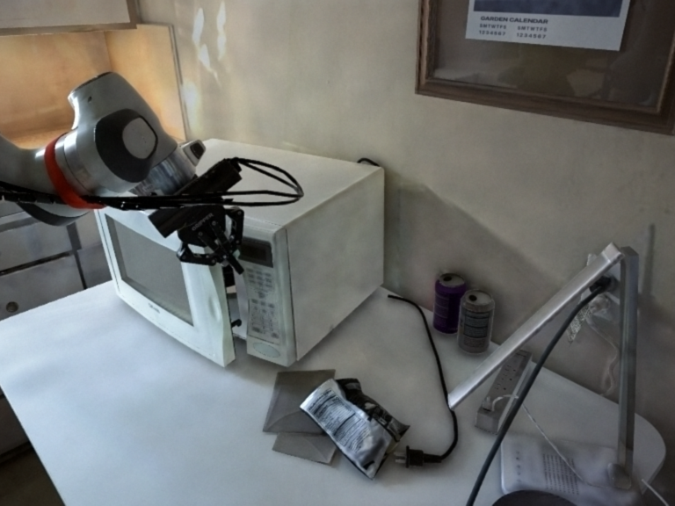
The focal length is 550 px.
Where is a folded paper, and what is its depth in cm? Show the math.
Pixel: (308, 444)
Edges: (277, 435), (336, 451)
Span in the image = sqrt((336 - 277)**2 + (451 - 435)**2) = 61 px
Actual span ~ 10.6 cm
Distance from the camera = focal length * actual span / span in the image = 550 * 10.6 / 61 = 95.6 cm
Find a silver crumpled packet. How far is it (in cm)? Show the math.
Pixel: (328, 407)
Edges: (317, 388), (390, 453)
Span in the image = sqrt((390 - 317)**2 + (453 - 388)**2) = 98 px
Actual span ~ 16.3 cm
Distance from the camera = focal length * actual span / span in the image = 550 * 16.3 / 98 = 91.5 cm
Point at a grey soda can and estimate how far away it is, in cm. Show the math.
Pixel: (481, 303)
Edges: (471, 354), (479, 289)
Span in the image = sqrt((479 - 471)**2 + (354 - 289)**2) = 65 px
Actual span ~ 13.0 cm
Distance from the camera = focal length * actual span / span in the image = 550 * 13.0 / 65 = 110.0 cm
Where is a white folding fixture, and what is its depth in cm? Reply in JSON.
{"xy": [521, 456], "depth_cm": 85.9}
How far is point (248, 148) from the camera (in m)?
1.36
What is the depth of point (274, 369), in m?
1.09
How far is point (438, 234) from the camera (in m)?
1.17
